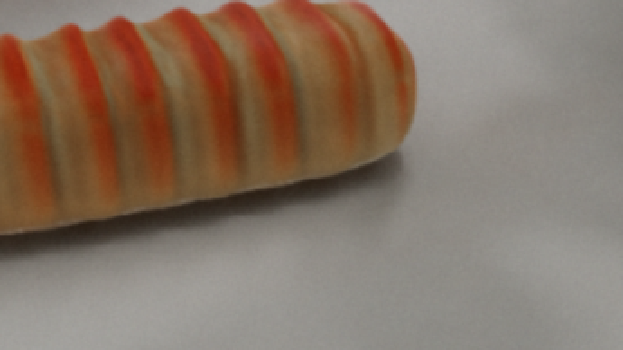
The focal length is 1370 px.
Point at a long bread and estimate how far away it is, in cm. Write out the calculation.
Pixel: (130, 83)
Endpoints: (132, 23), (162, 209)
Apparent size = √((162 − 132)² + (209 − 23)²) = 188 px
Physical size ≈ 5.1 cm
Distance from the camera = focal length × physical size ÷ apparent size = 1370 × 5.1 ÷ 188 = 37.2 cm
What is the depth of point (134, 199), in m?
0.355
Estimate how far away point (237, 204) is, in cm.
37.3
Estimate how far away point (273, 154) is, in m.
0.360
